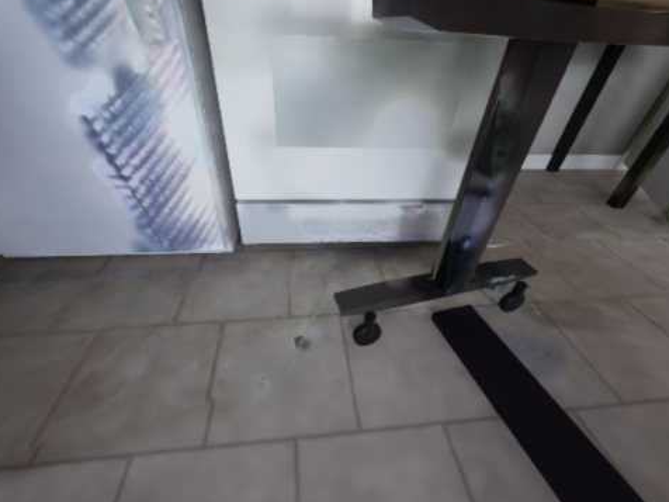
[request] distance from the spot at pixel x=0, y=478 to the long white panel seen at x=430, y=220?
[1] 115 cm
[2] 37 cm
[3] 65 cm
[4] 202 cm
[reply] [1] 115 cm
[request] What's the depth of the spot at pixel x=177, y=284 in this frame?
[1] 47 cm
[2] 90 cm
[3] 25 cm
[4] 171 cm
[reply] [2] 90 cm
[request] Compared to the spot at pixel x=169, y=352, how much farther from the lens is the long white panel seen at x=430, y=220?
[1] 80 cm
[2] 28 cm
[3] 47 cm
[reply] [2] 28 cm
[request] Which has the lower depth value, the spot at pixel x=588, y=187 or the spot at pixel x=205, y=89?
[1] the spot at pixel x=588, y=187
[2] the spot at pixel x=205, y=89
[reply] [2] the spot at pixel x=205, y=89
